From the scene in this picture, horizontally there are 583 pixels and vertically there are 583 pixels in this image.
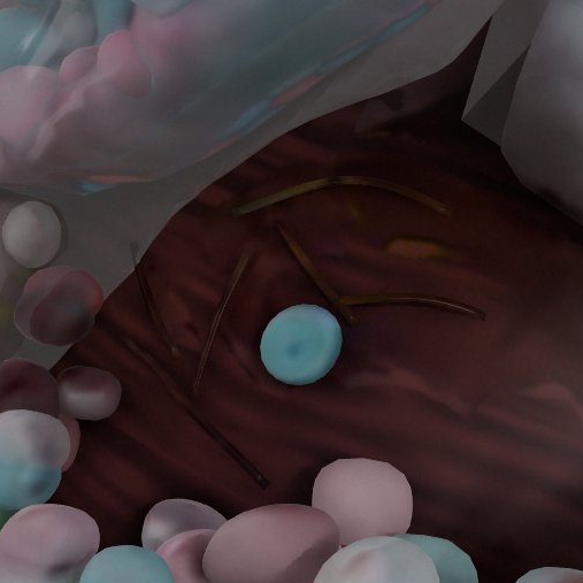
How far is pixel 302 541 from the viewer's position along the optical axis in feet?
0.496

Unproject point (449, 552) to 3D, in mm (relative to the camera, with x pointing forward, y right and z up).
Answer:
(174, 41, -68)

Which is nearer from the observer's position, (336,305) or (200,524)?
(200,524)

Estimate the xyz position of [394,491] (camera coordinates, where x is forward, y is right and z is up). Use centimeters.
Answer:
(19.4, 3.0, -5.8)

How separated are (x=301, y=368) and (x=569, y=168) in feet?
0.345

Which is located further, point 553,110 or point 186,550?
point 553,110

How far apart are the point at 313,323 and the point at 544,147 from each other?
0.091 metres

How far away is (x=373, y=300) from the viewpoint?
0.763 feet

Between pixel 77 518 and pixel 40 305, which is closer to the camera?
pixel 77 518

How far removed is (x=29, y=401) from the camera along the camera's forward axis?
207 mm

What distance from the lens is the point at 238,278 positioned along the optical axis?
239 mm

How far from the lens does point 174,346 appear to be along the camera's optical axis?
23.5 centimetres

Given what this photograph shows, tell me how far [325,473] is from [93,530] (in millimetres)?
69

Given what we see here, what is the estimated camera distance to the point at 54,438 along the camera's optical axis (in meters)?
0.195

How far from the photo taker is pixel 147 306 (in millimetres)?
238

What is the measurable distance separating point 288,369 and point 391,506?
0.177ft

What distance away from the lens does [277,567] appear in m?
0.150
